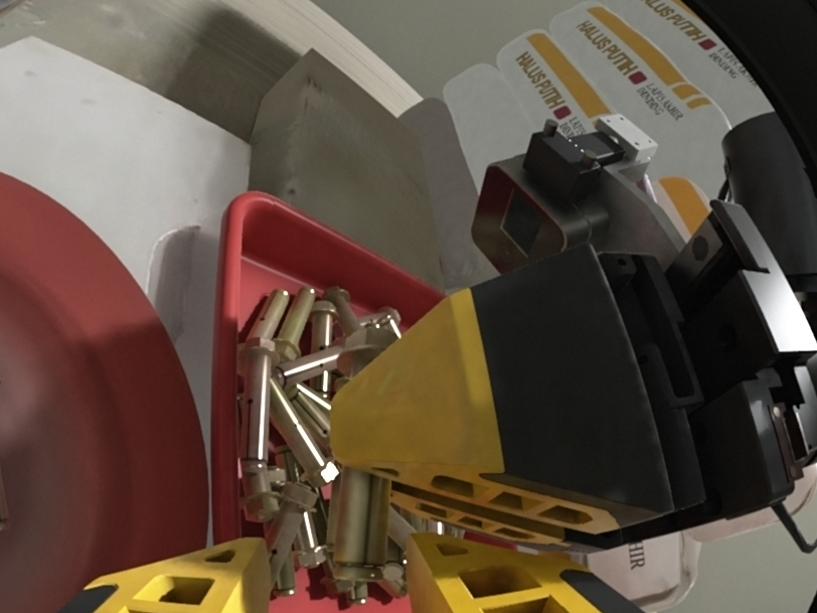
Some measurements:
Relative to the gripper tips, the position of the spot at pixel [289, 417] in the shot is higher.
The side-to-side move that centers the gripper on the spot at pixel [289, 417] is 0.8 inches left.
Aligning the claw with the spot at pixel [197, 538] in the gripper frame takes 2.0 inches left and 1.6 inches down.
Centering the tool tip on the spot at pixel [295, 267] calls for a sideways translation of 0.8 inches left.
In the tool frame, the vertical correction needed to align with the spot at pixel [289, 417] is 1.0 inches down.
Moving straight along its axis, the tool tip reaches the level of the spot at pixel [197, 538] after 1.8 inches.
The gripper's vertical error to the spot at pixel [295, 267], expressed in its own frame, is 1.1 inches up.
